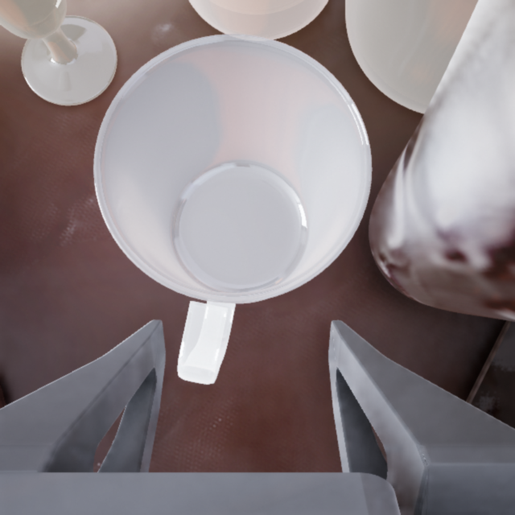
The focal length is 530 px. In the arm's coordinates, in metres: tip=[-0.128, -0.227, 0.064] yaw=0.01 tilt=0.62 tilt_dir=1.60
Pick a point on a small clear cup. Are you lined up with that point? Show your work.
Small clear cup: at (189, 158)
Where the gripper would land if it went straight down: (251, 330)
Error right in the picture: about -0.023 m
Error up in the picture: about 0.066 m
Picture right, in the arm's axes = (cos(yaw), sin(yaw)) = (cos(0.01), sin(0.01)) = (1.000, 0.010)
Picture up, in the arm's axes = (-sin(yaw), cos(yaw)) = (-0.010, 1.000)
Move = error right * picture right + error up * picture up = -0.023 * (1.000, 0.010) + 0.066 * (-0.010, 1.000) = (-0.024, 0.066) m
Target = tip + move = (-0.128, -0.227) + (-0.024, 0.066) = (-0.152, -0.161) m
Length of the move = sqrt((-0.024)^2 + 0.066^2) = 0.070 m
Lined up (within 0.02 m)? 0.070 >= 0.02, so no
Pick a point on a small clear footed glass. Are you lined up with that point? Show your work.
Small clear footed glass: at (55, 60)
Where the gripper would land if it went straight down: (251, 330)
Error right in the picture: about -0.084 m
Error up in the picture: about 0.114 m
Picture right, in the arm's axes = (cos(yaw), sin(yaw)) = (cos(0.01), sin(0.01)) = (1.000, 0.010)
Picture up, in the arm's axes = (-sin(yaw), cos(yaw)) = (-0.010, 1.000)
Move = error right * picture right + error up * picture up = -0.084 * (1.000, 0.010) + 0.114 * (-0.010, 1.000) = (-0.085, 0.113) m
Target = tip + move = (-0.128, -0.227) + (-0.085, 0.113) = (-0.213, -0.114) m
Length of the move = sqrt((-0.085)^2 + 0.113^2) = 0.141 m
Lined up (within 0.02 m)? 0.141 >= 0.02, so no
